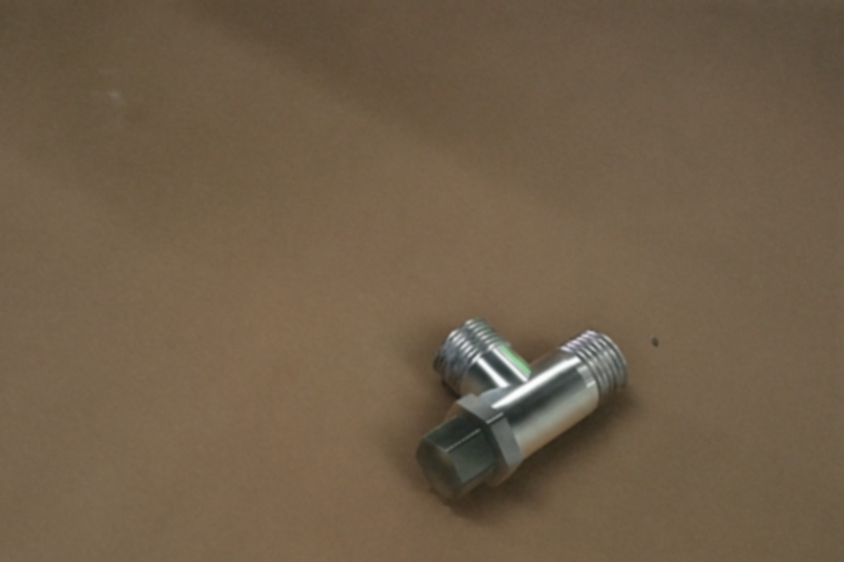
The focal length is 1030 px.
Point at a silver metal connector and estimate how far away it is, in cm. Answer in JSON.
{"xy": [484, 368], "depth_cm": 25.8}
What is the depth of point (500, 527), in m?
0.256
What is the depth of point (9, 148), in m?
0.306
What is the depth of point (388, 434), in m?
0.267
